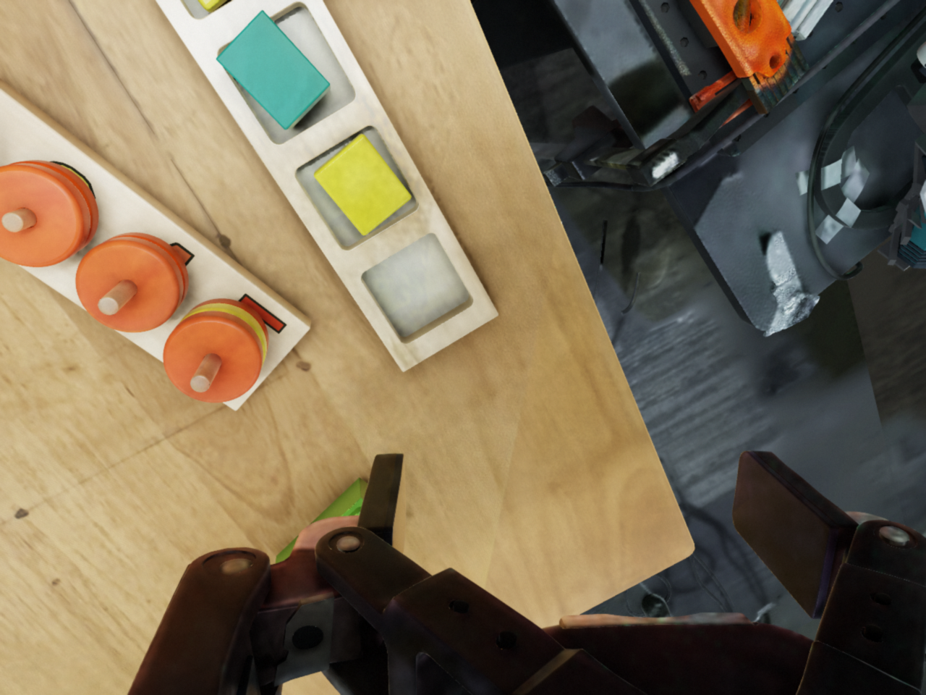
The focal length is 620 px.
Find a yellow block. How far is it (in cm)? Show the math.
Position in the image: (371, 184)
Edges: (337, 152), (388, 216)
Size in pixels = sqrt((388 - 337)^2 + (216 - 152)^2) = 82 px
True size ≈ 3.2 cm
Depth = focal length * true size / size in pixels = 620 * 3.2 / 82 = 24.2 cm
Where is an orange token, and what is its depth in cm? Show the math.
Position in the image: (209, 325)
Edges: (213, 310), (213, 402)
Size in pixels = 402 - 310 = 92 px
True size ≈ 3.7 cm
Depth = focal length * true size / size in pixels = 620 * 3.7 / 92 = 24.9 cm
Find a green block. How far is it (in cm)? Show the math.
Position in the image: (270, 49)
Edges: (250, 94), (297, 48)
Size in pixels = sqrt((297 - 250)^2 + (94 - 48)^2) = 66 px
True size ≈ 2.3 cm
Depth = focal length * true size / size in pixels = 620 * 2.3 / 66 = 21.6 cm
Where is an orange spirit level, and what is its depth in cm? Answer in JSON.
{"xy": [754, 57], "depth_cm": 38.3}
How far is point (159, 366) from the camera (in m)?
0.284
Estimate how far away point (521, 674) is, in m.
0.076
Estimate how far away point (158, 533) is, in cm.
31.3
